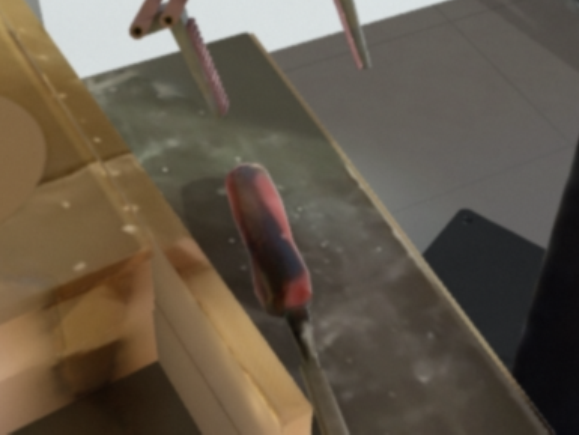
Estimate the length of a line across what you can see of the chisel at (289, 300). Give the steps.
True size ≈ 3.0 cm
Edge pixels: (263, 308), (311, 294)
Size in pixels = √((311 − 263)² + (308 − 294)²) = 50 px
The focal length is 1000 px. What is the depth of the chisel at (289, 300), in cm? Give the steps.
Distance = focal length × true size / size in pixels = 1000 × 3.0 / 50 = 60.0 cm
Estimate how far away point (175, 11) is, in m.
0.552
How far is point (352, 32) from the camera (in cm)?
56.4
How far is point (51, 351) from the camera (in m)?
0.523
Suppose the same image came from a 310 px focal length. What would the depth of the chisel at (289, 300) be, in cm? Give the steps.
Distance = focal length × true size / size in pixels = 310 × 3.0 / 50 = 18.6 cm
